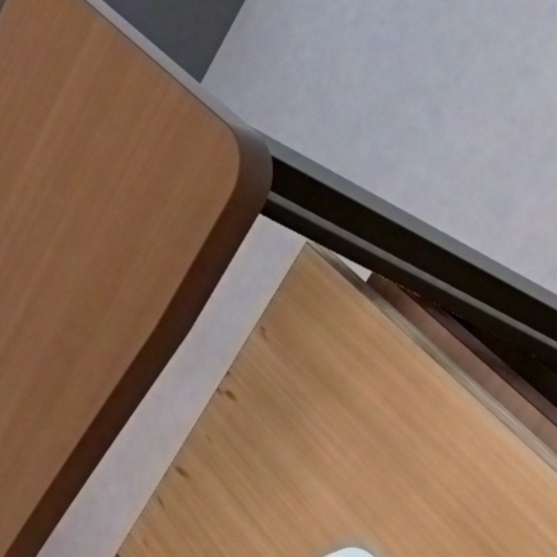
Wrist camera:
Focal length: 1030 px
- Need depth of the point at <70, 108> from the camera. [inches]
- 14.0 in
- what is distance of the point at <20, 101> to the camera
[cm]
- 37.5 cm
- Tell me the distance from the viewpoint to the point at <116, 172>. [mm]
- 335 mm
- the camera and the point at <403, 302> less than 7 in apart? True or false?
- false
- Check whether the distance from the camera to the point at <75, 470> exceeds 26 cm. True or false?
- true
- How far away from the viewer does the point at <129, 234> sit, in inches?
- 12.9 in
